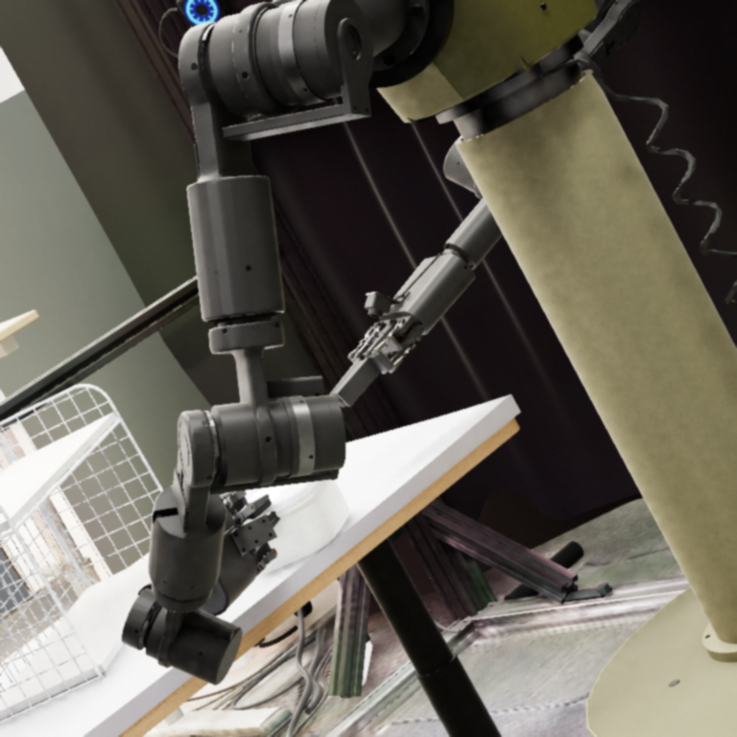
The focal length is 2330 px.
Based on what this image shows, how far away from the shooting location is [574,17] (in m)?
2.291

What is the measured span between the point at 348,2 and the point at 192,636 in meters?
0.615

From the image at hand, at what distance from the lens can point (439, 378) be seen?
3962mm

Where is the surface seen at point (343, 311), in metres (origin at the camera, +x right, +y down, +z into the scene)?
(-0.045, -0.100, 4.074)

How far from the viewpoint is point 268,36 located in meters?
1.953

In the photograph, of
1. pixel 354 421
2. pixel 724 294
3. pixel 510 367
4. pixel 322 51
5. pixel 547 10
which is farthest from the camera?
pixel 354 421

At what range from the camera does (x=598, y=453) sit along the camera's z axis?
3.803m

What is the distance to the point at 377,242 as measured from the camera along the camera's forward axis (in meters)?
3.917

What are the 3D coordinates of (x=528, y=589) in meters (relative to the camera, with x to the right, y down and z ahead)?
(0.284, 0.394, 4.144)

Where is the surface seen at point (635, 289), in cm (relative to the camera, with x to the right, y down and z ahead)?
(26.5, -7.9, 230.8)

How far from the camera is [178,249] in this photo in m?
4.033

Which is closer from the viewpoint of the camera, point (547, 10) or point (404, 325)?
point (547, 10)

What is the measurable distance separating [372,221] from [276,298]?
1.918m

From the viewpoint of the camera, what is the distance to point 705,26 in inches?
126.99

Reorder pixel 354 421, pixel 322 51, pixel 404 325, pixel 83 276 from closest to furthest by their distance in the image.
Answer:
pixel 322 51 → pixel 404 325 → pixel 354 421 → pixel 83 276

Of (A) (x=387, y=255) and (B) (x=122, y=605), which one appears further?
(A) (x=387, y=255)

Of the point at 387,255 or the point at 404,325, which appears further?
the point at 387,255

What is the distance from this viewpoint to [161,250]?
4016 millimetres

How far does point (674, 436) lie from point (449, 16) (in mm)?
496

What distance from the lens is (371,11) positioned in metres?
2.074

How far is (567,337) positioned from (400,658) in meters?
1.993

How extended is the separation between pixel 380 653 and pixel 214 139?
97.43 inches

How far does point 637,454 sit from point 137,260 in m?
1.771
